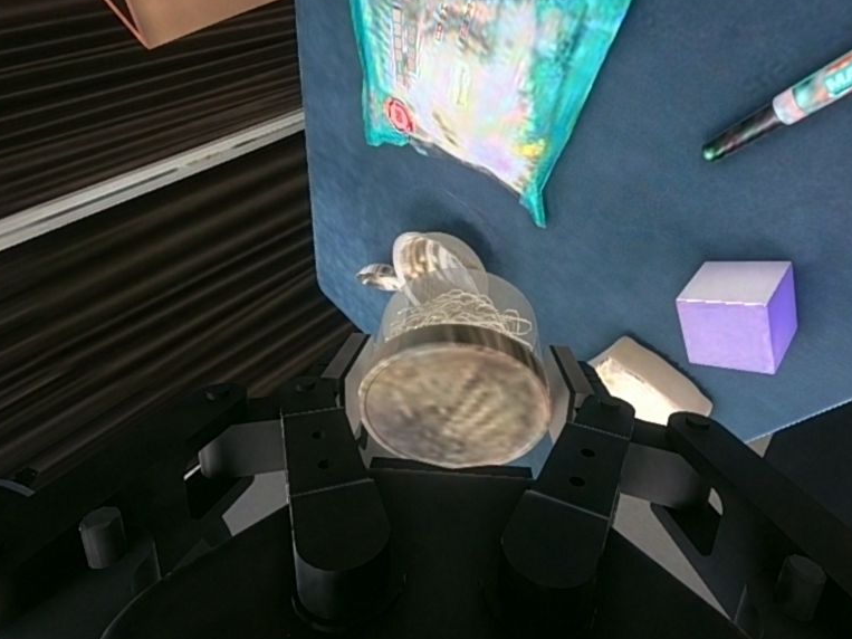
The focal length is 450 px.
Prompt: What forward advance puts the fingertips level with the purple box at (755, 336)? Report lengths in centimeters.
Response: 11.7 cm

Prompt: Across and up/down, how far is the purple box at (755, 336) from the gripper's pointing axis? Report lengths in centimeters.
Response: Right: 17.2 cm, then down: 3.0 cm

